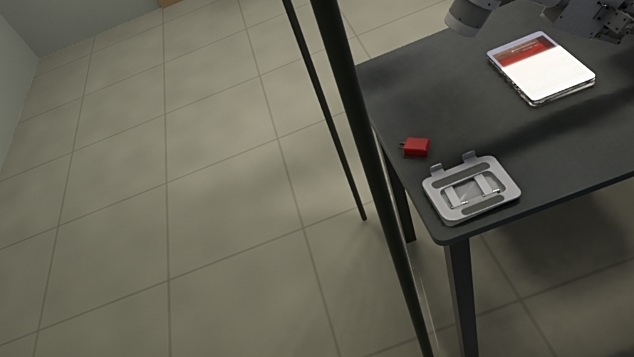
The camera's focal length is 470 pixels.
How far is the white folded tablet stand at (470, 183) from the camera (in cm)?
85.7
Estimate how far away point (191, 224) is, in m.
2.104
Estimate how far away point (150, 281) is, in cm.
196.2
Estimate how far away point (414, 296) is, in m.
0.765
